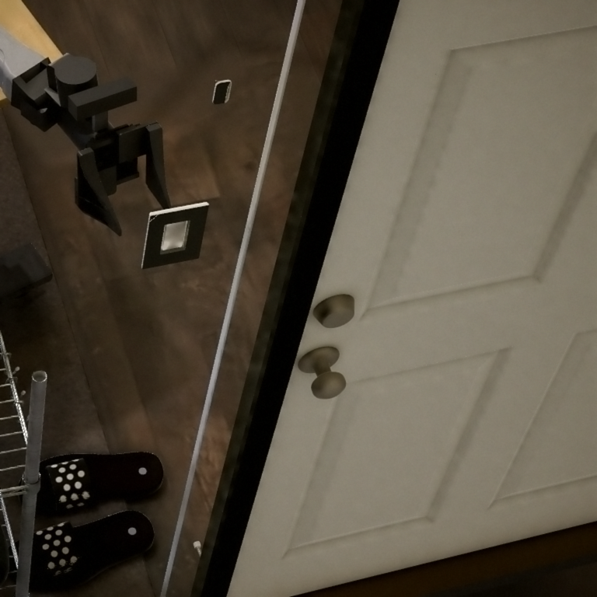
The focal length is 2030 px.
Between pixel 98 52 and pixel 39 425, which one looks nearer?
pixel 39 425

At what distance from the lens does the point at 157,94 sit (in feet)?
14.52

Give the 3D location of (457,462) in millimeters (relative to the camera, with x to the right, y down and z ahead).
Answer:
(274, 282, 3491)

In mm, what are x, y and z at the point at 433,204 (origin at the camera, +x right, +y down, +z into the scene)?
(182, -126, 2734)

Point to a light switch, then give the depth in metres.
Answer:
[179, 241], 2.706 metres

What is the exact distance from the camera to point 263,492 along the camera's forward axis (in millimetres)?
3330

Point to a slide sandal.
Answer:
[56, 493]

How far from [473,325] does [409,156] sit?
52.5 cm

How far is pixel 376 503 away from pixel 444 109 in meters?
1.13

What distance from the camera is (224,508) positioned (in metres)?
3.35

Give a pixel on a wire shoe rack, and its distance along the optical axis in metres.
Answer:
[28,475], 3.177 metres

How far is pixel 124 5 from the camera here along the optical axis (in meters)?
4.55

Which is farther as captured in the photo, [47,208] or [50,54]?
[47,208]

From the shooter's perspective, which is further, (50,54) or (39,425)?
(50,54)

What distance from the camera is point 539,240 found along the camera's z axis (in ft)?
9.59

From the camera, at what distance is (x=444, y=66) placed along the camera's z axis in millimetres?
2478

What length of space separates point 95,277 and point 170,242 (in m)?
1.46

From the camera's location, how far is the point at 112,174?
8.992 ft

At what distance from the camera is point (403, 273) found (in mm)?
2865

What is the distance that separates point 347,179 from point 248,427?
669 millimetres
